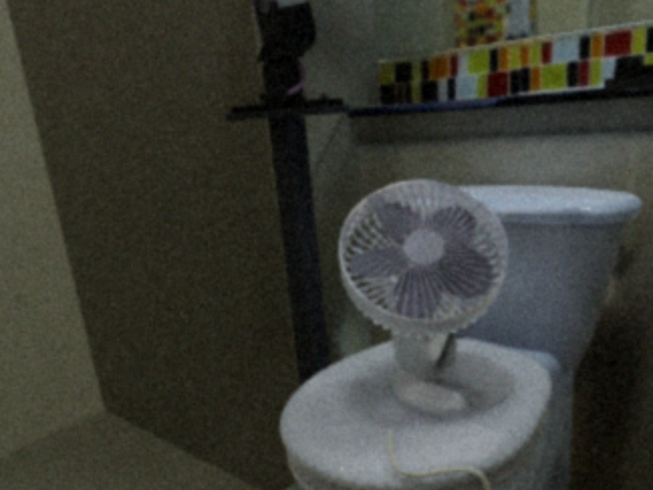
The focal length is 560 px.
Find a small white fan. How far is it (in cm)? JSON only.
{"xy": [424, 277], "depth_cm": 69.4}
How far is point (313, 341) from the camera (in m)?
1.011
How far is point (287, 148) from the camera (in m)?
0.908
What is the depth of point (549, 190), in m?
0.981
